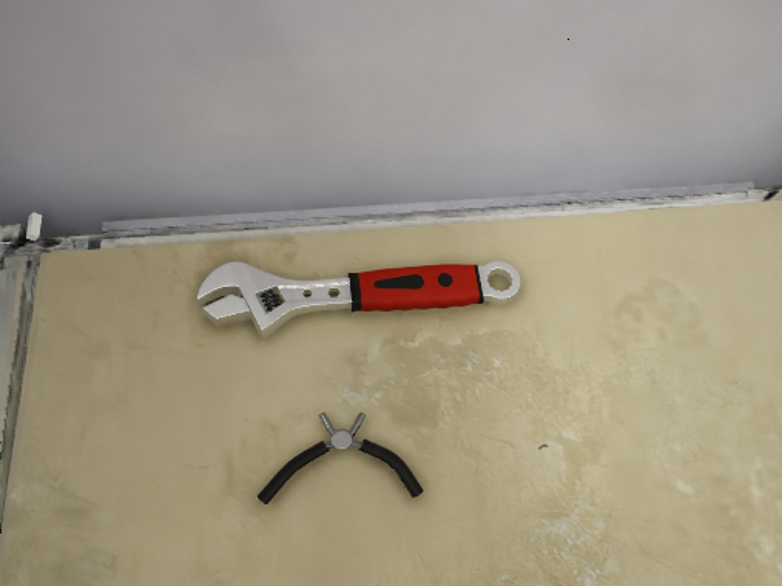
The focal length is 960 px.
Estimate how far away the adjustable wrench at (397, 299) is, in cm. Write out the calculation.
Real size ~ 25.0 cm
Endpoints: (197, 301), (512, 299)
Size in the image = sqrt((512 - 197)**2 + (301 - 299)**2) = 315 px
Depth = focal length * real size / size in the image = 960 * 25.0 / 315 = 76.2 cm
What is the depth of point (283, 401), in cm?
73.2
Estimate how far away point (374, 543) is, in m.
0.683
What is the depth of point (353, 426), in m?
0.720
